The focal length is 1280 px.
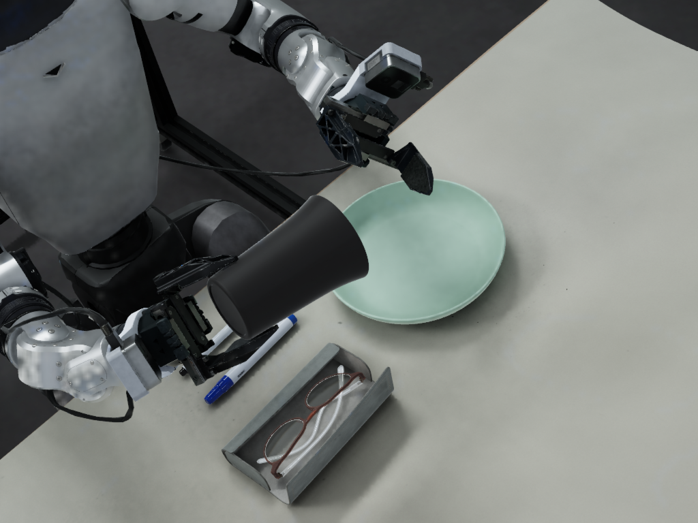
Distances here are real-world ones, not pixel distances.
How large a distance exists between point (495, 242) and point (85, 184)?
17.22 inches

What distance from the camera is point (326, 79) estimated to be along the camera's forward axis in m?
1.300

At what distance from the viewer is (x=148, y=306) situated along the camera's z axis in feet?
5.073

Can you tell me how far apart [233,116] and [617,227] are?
1.510 m

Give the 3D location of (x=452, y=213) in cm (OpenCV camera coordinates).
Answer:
(11.2, -5.2, 138.7)

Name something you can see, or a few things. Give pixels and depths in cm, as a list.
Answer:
- glasses [292,429]: 122.9 cm
- black cup [320,243]: 107.3 cm

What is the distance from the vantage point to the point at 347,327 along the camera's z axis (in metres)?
1.323

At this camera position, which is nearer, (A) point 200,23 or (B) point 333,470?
(B) point 333,470

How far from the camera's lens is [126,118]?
1349mm

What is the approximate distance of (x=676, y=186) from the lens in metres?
1.364

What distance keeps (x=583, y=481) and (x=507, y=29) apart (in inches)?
68.55

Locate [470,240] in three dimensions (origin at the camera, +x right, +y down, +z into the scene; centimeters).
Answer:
(12.9, -2.2, 135.9)

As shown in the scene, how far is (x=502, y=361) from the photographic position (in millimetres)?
1263

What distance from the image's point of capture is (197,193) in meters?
2.606

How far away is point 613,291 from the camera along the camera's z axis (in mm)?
1292

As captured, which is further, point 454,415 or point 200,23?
point 200,23

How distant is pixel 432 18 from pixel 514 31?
1.288 metres

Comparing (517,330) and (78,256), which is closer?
(517,330)
